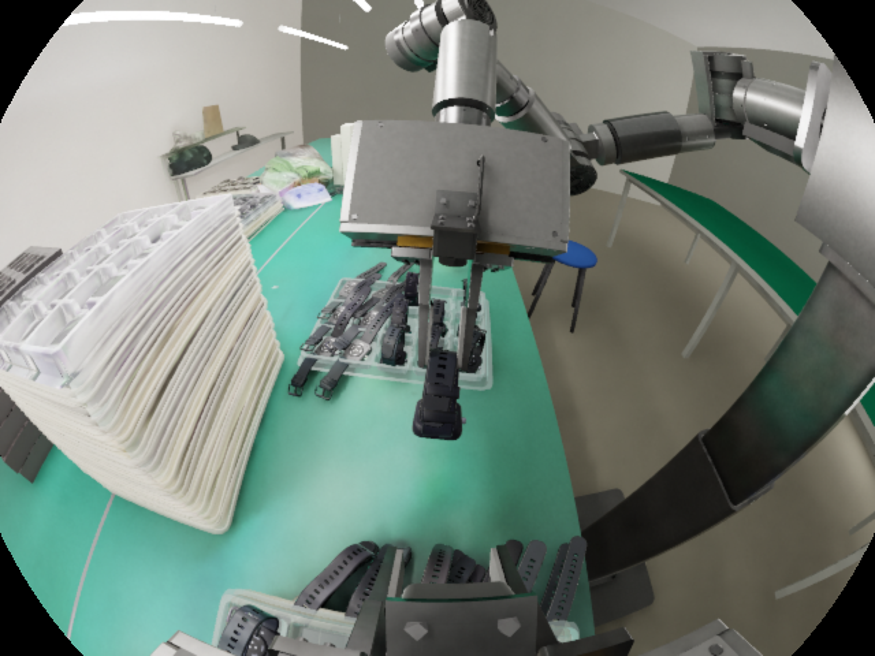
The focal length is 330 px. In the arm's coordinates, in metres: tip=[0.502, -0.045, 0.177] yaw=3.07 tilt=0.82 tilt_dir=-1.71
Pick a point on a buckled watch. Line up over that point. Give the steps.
Buckled watch: pixel (438, 398)
Going straight down, the gripper lands at: (428, 592)
Error right in the image ≈ -0.003 m
Error up in the image ≈ 0.106 m
Image right, in the arm's axes = (cos(yaw), sin(yaw)) = (cos(3.07), sin(3.07)) = (-0.997, 0.072)
Image up, in the arm's axes = (-sin(yaw), cos(yaw)) = (-0.072, -0.997)
Move = error right * image right + error up * image up = -0.003 * (-0.997, 0.072) + 0.106 * (-0.072, -0.997) = (-0.005, -0.106) m
New position = tip + move = (0.502, -0.045) + (-0.005, -0.106) = (0.497, -0.151) m
Distance to move = sqrt((-0.005)^2 + (-0.106)^2) = 0.106 m
Lined up to begin with (within 0.02 m)? 0.106 >= 0.02, so no
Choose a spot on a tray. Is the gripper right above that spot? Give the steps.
Tray: pixel (218, 479)
Going straight down, the gripper lands at: (428, 592)
Error right in the image ≈ -0.235 m
Error up in the image ≈ 0.082 m
Image right, in the arm's axes = (cos(yaw), sin(yaw)) = (cos(3.07), sin(3.07)) = (-0.997, 0.072)
Image up, in the arm's axes = (-sin(yaw), cos(yaw)) = (-0.072, -0.997)
Move = error right * image right + error up * image up = -0.235 * (-0.997, 0.072) + 0.082 * (-0.072, -0.997) = (0.228, -0.099) m
New position = tip + move = (0.502, -0.045) + (0.228, -0.099) = (0.730, -0.144) m
Distance to move = sqrt(0.228^2 + (-0.099)^2) = 0.249 m
Lined up (within 0.02 m)? 0.249 >= 0.02, so no
